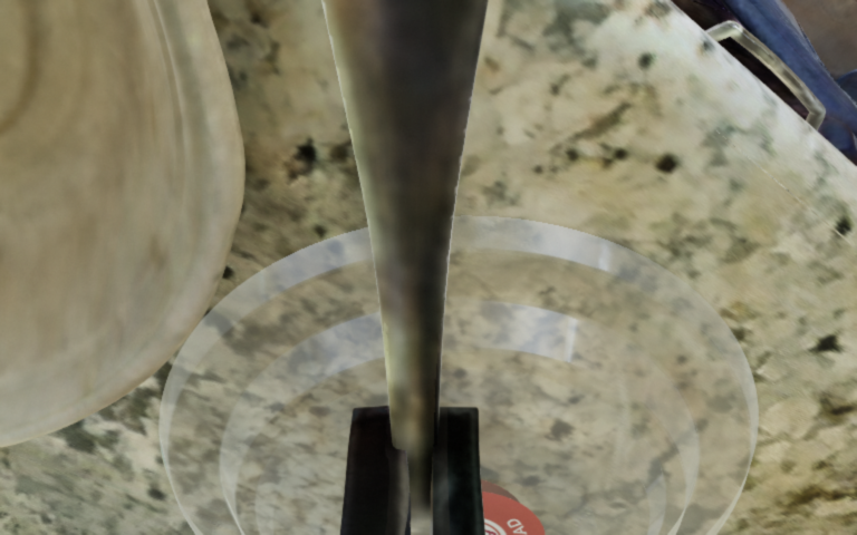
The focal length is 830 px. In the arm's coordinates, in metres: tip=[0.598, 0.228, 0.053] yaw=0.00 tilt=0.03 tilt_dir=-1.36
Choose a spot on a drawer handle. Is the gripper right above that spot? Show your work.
Drawer handle: pixel (776, 68)
Where the gripper would land: (419, 108)
Error right in the picture ≈ 0.148 m
Error up in the picture ≈ -0.036 m, ignoring height (the point only appears above the landing spot because of the viewpoint)
Picture right, in the arm's axes = (cos(yaw), sin(yaw)) = (cos(0.00), sin(0.00)) = (1.000, 0.000)
Picture up, in the arm's axes = (-sin(yaw), cos(yaw)) = (0.000, 1.000)
Move = error right × picture right + error up × picture up = 0.148 × (1.000, 0.000) + (-0.036) × (0.000, 1.000) = (0.148, -0.036) m
New position = tip + move = (0.598, 0.228) + (0.148, -0.036) = (0.746, 0.192) m
Length of the move = √(0.148² + (-0.036)²) = 0.152 m
Lined up (within 0.02 m)? 0.152 ≥ 0.02, so no
